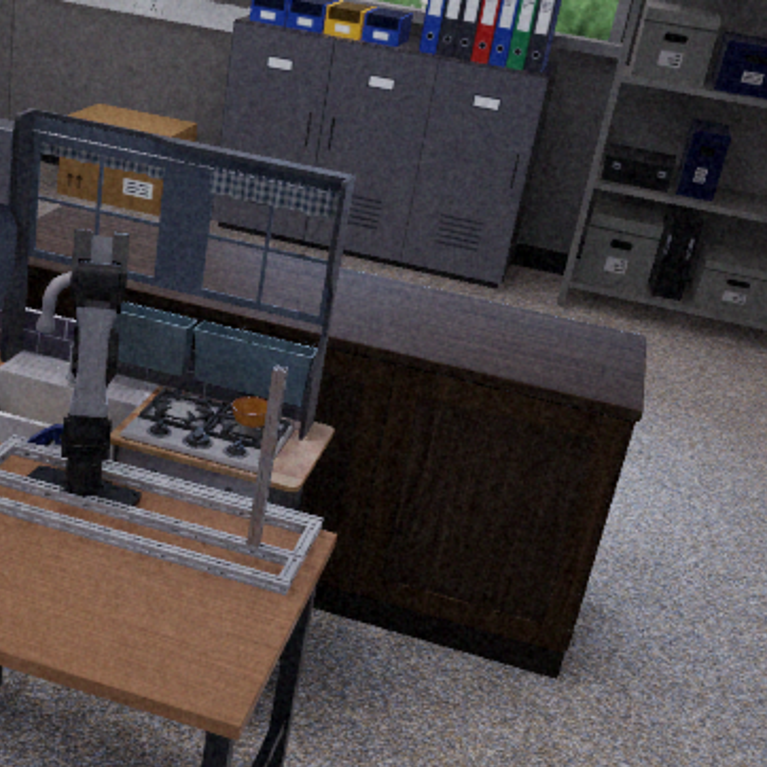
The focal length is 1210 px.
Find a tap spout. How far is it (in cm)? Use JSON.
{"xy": [49, 297], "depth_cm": 235.5}
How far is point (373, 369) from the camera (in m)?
2.549
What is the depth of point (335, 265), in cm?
230.1
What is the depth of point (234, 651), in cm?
177.3
